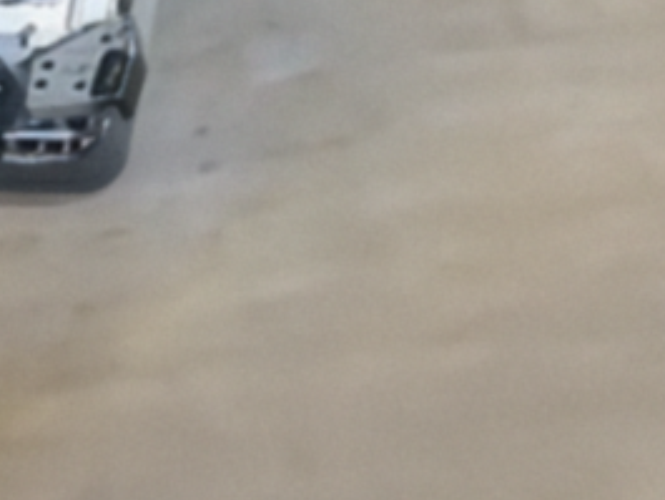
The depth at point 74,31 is 34.1 centimeters.
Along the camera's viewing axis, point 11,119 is 33.5 centimeters out.
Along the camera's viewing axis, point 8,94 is 33.3 centimeters out.
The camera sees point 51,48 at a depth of 33.9 centimeters.
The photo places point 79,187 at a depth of 34.1 centimeters.
